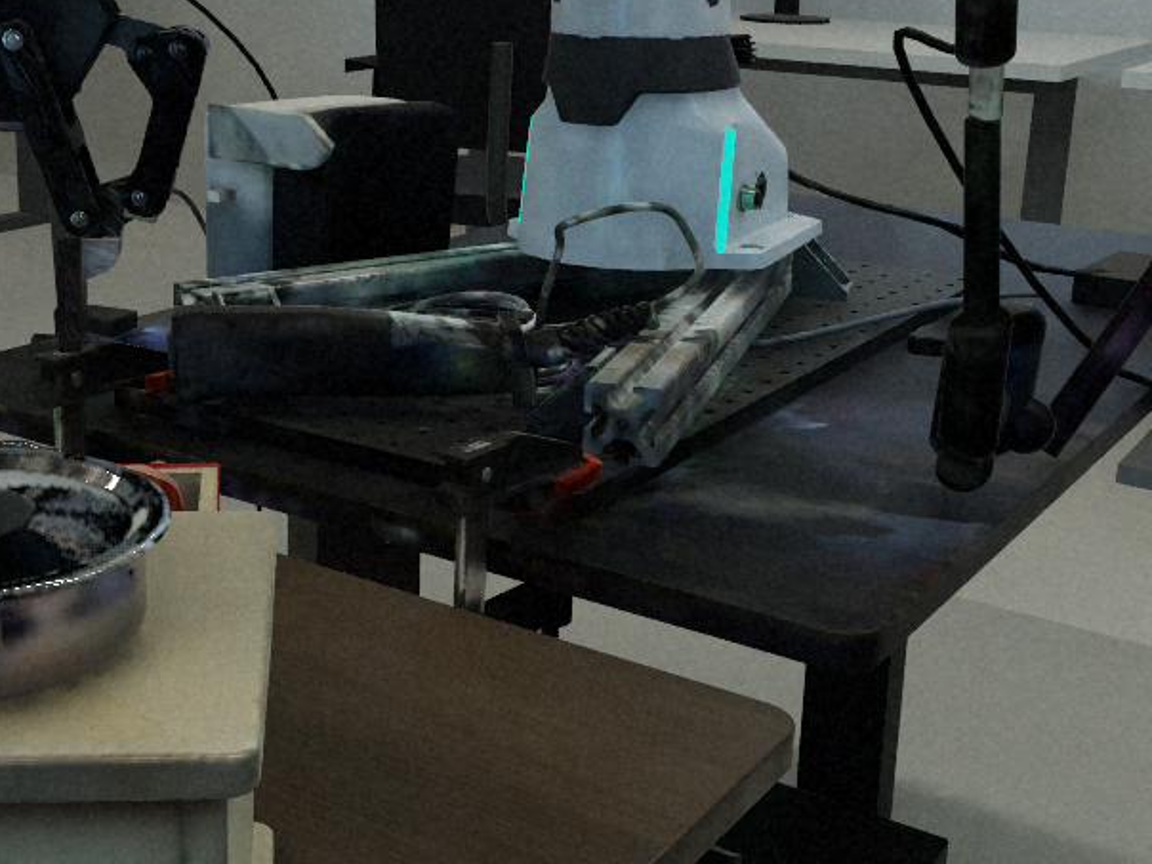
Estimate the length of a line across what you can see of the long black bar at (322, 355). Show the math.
Physical span ≈ 21.9 cm
Opposite edges: (167, 356), (577, 354)
Apparent span = sqrt((577 - 167)^2 + (356 - 354)^2) = 410 px
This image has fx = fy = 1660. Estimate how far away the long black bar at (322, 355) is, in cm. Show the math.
Distance = focal length * physical span / apparent span = 1660 * 21.9 / 410 = 88.7 cm
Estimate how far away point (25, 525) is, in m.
0.38
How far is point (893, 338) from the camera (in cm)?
110.4
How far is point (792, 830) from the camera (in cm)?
150.2
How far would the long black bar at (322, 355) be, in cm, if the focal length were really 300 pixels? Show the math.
Distance = focal length * physical span / apparent span = 300 * 21.9 / 410 = 16.0 cm
